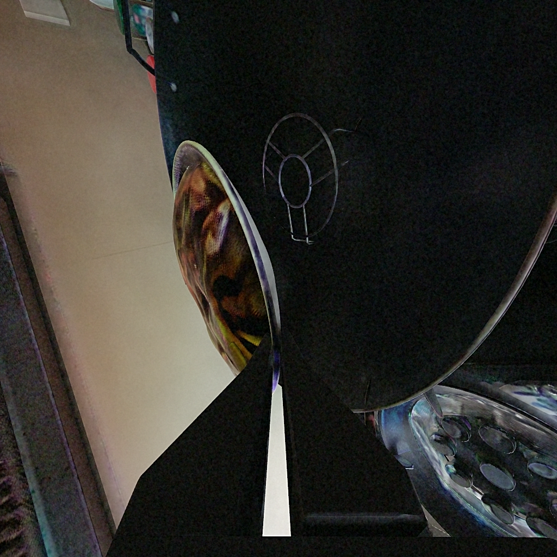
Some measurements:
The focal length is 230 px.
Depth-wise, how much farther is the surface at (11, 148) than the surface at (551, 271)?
roughly 9.1 inches
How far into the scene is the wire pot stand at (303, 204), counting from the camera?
roughly 10.5 inches
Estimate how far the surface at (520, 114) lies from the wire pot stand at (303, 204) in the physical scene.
roughly 7.8 inches
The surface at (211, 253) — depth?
roughly 4.5 inches
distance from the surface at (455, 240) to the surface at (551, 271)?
roughly 5.9 inches
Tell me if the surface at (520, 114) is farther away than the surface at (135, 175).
nope
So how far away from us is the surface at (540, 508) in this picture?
roughly 9.5 inches
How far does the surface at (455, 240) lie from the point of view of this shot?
roughly 4.9 inches
